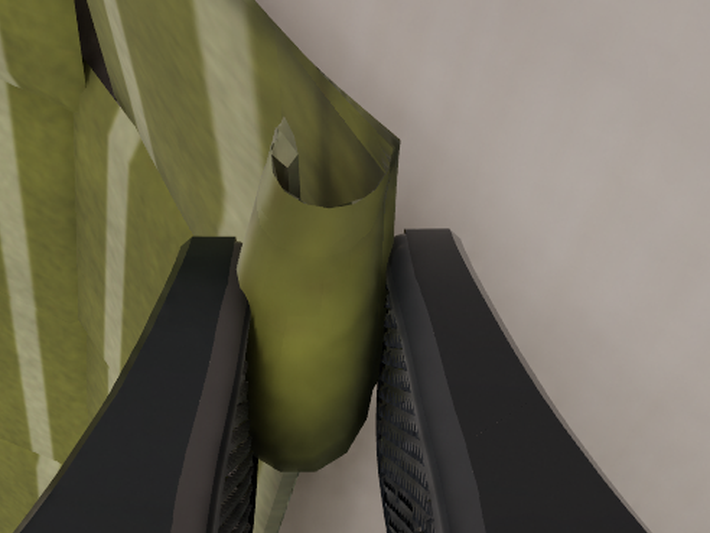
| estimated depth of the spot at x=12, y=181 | 21.7 centimetres |
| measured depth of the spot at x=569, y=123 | 16.3 centimetres |
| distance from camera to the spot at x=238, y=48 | 11.1 centimetres |
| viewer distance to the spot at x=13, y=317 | 25.6 centimetres |
